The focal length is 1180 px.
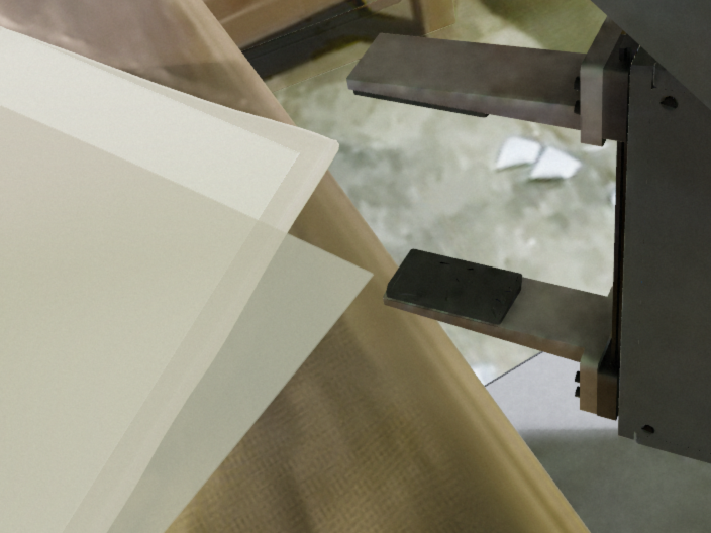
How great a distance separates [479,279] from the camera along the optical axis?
16.52 inches

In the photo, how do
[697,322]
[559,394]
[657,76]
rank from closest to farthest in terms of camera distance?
[657,76] → [697,322] → [559,394]

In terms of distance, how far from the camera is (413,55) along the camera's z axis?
0.36 metres

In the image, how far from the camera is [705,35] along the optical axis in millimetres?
206

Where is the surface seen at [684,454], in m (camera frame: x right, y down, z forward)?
(0.110, 0.063, 0.395)

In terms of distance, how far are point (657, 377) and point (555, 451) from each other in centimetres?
54.9

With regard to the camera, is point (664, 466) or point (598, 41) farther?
point (664, 466)

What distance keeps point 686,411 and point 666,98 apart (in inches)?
4.80

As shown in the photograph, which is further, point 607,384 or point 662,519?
point 662,519

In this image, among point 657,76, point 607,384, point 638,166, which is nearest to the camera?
point 657,76

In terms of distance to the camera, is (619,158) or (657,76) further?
(619,158)

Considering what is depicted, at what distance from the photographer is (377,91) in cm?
35.4

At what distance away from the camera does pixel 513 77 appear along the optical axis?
0.34 meters

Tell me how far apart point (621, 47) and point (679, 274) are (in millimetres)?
72

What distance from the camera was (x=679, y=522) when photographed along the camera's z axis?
0.86 meters

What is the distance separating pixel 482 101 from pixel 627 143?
43mm

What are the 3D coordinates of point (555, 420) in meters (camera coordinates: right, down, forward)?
(0.157, 0.120, 0.924)

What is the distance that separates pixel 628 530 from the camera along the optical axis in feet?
2.83

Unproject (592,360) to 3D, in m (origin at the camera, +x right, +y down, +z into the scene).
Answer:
(0.078, 0.031, 0.390)

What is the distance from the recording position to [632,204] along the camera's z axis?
12.92 inches

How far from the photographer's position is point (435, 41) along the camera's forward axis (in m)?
0.36

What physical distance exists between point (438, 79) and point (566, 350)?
10.9cm
